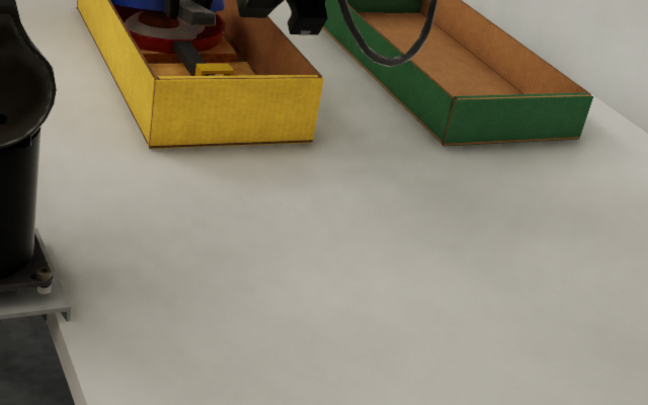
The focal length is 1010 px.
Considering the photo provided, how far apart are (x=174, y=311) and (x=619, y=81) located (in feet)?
1.907

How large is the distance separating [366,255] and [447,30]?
0.490 meters

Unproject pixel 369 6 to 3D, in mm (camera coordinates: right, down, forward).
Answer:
(51, -220, 1134)

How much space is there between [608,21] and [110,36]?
0.490 metres

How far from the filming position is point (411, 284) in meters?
0.678

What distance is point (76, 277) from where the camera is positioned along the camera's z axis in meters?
0.622

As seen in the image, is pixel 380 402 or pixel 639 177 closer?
pixel 380 402

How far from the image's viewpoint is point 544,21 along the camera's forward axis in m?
1.101

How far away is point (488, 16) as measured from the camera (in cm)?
119.1

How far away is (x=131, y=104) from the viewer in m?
0.825

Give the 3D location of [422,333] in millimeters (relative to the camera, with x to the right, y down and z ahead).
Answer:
(62, 82, 632)

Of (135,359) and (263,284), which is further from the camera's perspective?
(263,284)

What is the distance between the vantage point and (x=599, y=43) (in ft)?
3.363

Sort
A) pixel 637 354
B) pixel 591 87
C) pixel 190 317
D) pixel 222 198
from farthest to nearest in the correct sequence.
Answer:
pixel 591 87 → pixel 222 198 → pixel 637 354 → pixel 190 317

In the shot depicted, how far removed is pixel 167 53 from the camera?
0.914 meters

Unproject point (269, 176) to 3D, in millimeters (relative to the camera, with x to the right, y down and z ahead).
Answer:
(-42, -20, 775)

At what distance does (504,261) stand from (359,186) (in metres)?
0.131

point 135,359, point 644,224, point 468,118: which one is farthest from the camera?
point 468,118

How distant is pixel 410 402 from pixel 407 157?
311 mm

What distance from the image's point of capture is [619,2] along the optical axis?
996 millimetres

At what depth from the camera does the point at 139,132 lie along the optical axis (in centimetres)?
80.4

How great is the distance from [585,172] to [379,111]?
19.0 cm

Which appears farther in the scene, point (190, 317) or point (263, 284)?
point (263, 284)
